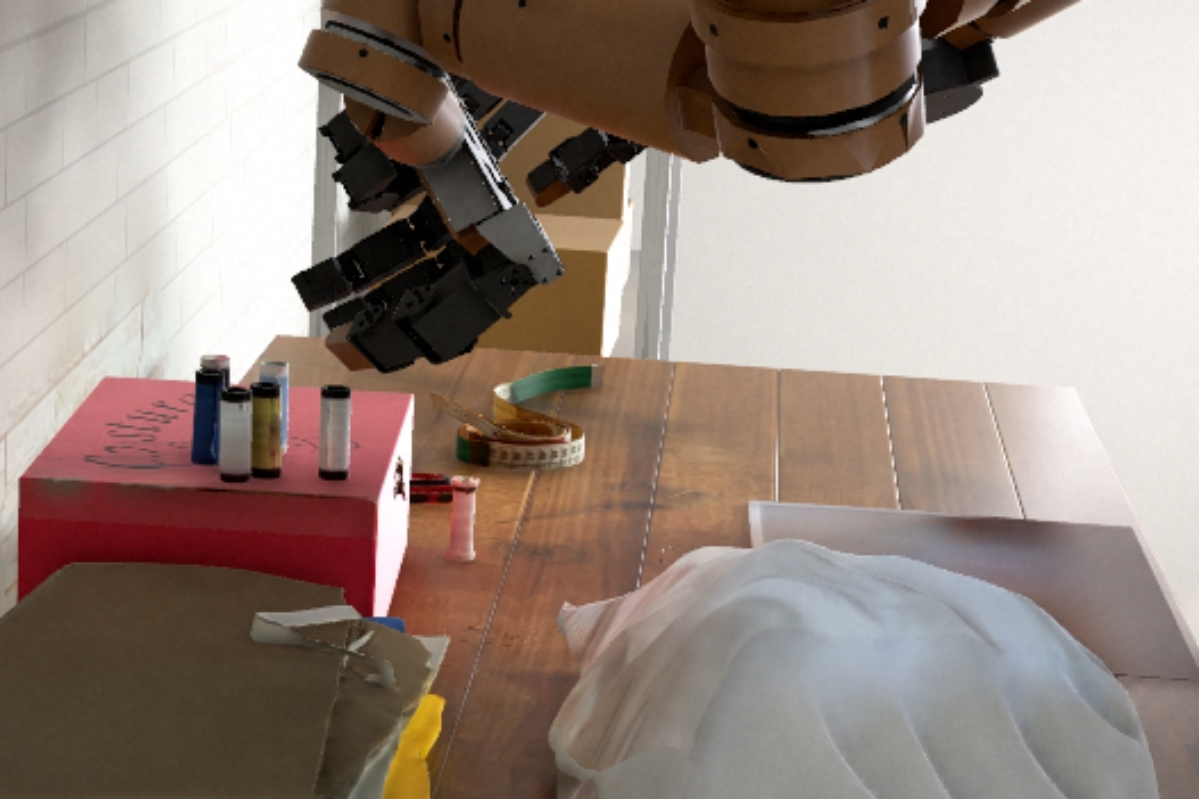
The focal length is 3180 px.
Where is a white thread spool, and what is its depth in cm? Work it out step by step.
Location: (337, 424)
Edge pixels: (334, 385), (334, 480)
Apparent size = 480 − 385 = 95 px
Real size ≈ 5.8 cm
Depth = focal length × real size / apparent size = 3180 × 5.8 / 95 = 194.1 cm
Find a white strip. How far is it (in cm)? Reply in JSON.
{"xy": [269, 627], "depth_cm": 174.9}
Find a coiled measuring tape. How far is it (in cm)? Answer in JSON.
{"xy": [506, 438], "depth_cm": 243.9}
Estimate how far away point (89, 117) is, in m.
2.471
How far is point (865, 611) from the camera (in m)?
1.672
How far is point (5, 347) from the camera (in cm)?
223.2
